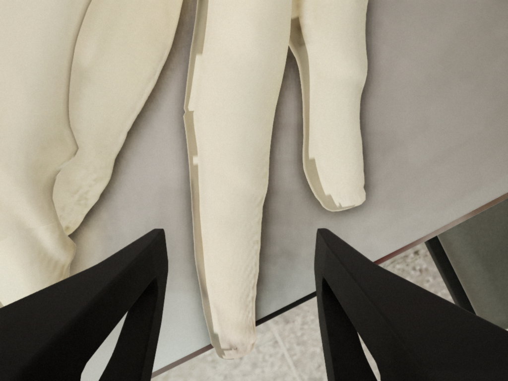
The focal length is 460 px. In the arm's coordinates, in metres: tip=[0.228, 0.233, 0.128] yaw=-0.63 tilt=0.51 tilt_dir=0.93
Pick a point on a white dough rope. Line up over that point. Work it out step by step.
White dough rope: pixel (224, 211)
Spot straight below the gripper: (243, 231)
Offset right in the picture ≈ -0.007 m
Offset up in the picture ≈ 0.008 m
Picture right, in the arm's axes = (cos(yaw), sin(yaw)) = (cos(-0.63), sin(-0.63)) = (0.808, -0.589)
Picture up, in the arm's axes = (-sin(yaw), cos(yaw)) = (0.589, 0.808)
Move = offset right × picture right + offset up × picture up = -0.007 × (0.808, -0.589) + 0.008 × (0.589, 0.808) = (-0.001, 0.011) m
Goal = tip + move = (0.228, 0.233) + (-0.001, 0.011) = (0.227, 0.244) m
Distance to move = √((-0.001)² + 0.011²) = 0.011 m
Lined up to begin with (within 0.02 m)? 0.011 < 0.02, so yes
